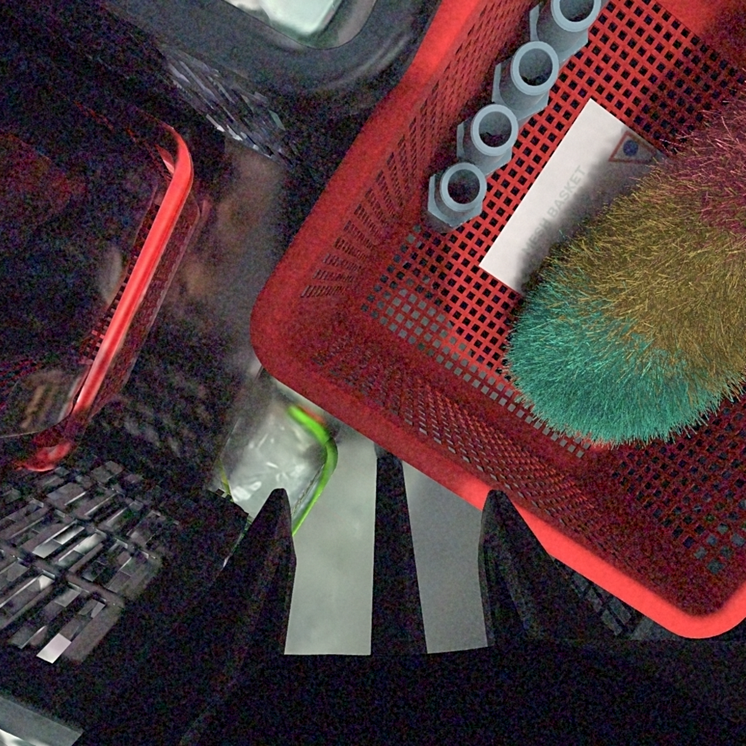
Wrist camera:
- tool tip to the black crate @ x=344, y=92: 13.4 cm
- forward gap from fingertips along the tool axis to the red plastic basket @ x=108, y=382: 19.7 cm
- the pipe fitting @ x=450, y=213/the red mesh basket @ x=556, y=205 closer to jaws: the pipe fitting
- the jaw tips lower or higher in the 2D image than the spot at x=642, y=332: lower
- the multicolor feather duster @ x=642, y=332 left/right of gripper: right
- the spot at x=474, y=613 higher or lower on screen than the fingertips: lower
